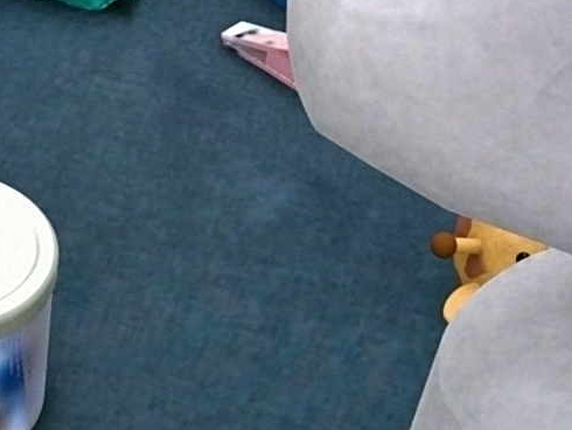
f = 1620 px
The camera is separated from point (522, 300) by 0.526 m.
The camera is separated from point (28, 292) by 0.687 m.
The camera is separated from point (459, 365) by 0.525 m.
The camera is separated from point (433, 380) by 0.541 m.
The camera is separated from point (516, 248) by 0.788 m.
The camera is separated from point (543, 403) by 0.498 m.
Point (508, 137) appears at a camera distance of 0.417 m.
